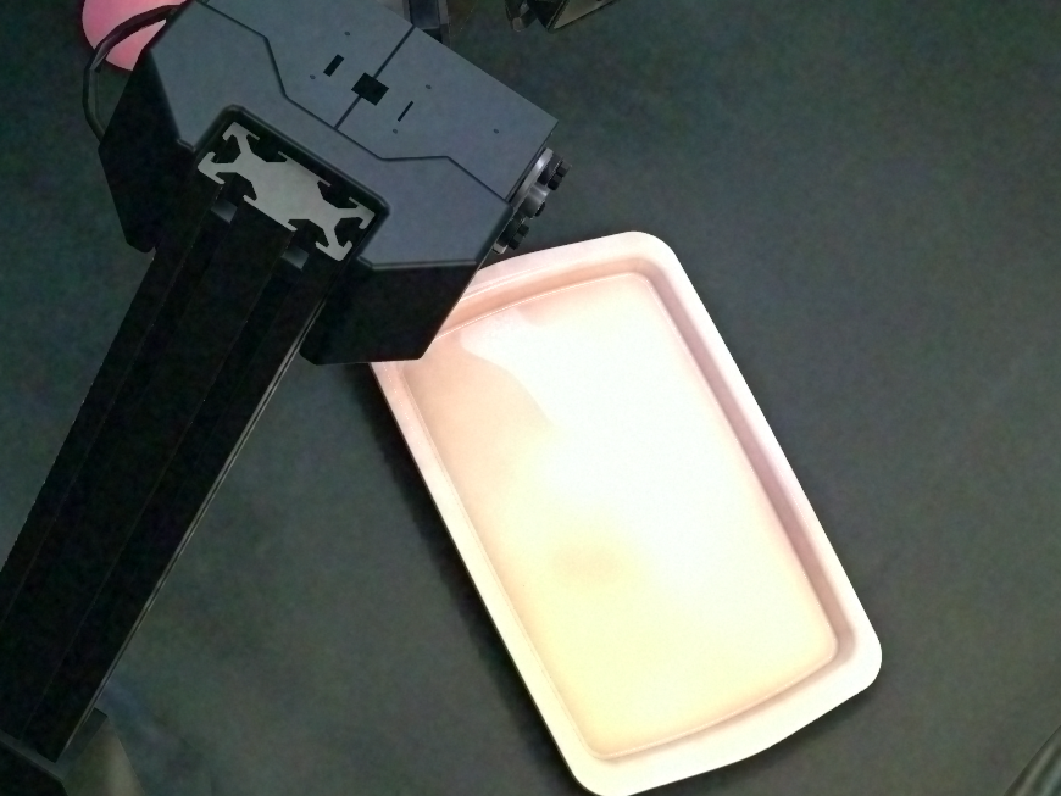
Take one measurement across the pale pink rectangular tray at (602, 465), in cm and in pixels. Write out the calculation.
Physical size ≈ 22.8 cm
Edge pixels: (500, 260), (748, 758)
Apparent size = √((748 − 500)² + (758 − 260)²) = 556 px
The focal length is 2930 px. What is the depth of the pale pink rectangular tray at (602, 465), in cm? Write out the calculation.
Depth = focal length × physical size / apparent size = 2930 × 22.8 / 556 = 120.2 cm
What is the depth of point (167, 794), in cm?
106.5
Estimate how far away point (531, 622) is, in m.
1.162
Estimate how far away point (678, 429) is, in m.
1.216
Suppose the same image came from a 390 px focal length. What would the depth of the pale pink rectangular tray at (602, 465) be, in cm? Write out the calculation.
Depth = focal length × physical size / apparent size = 390 × 22.8 / 556 = 16.0 cm
